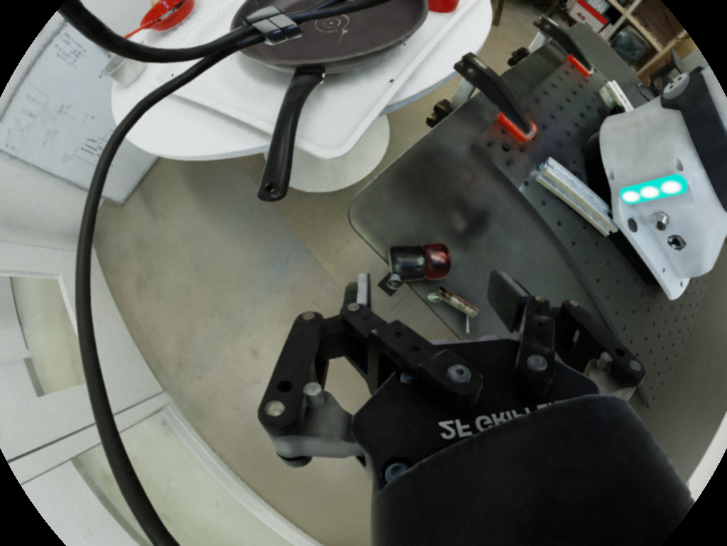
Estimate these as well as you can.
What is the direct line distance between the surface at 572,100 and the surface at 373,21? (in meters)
0.332 meters.

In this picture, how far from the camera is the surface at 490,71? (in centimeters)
19.7 centimeters.

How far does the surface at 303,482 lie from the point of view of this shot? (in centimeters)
101.8 centimeters.

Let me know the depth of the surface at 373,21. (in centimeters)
32.8 centimeters.

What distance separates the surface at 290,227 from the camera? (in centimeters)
107.3 centimeters.

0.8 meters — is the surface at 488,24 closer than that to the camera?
Yes.

